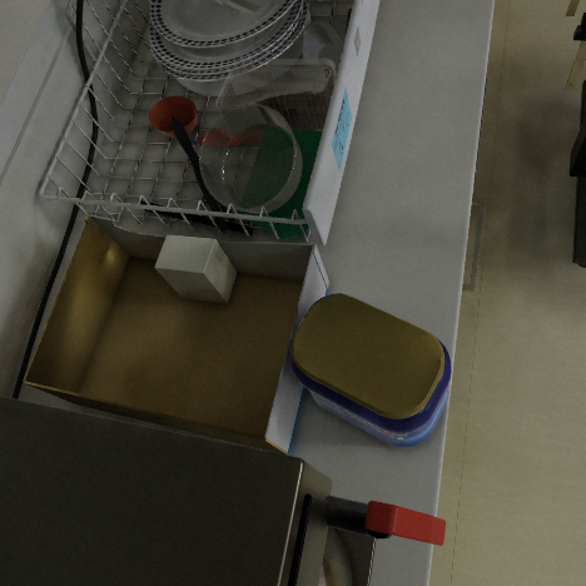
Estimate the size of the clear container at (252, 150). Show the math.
Real size ≈ 15.0 cm
Edge pixels: (225, 111), (274, 210)
Apparent size = √((274 − 225)² + (210 − 111)²) = 110 px
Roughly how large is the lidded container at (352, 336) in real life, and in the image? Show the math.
Real size ≈ 19.4 cm
Edge pixels: (295, 330), (445, 405)
Apparent size = √((445 − 295)² + (405 − 330)²) = 168 px
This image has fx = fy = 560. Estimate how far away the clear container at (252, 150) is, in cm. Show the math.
Depth = focal length × real size / apparent size = 560 × 15.0 / 110 = 76.4 cm
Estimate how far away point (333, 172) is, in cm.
76.1
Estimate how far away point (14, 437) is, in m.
0.312
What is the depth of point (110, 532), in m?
0.280
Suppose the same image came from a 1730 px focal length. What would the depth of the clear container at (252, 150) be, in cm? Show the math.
Depth = focal length × real size / apparent size = 1730 × 15.0 / 110 = 235.9 cm
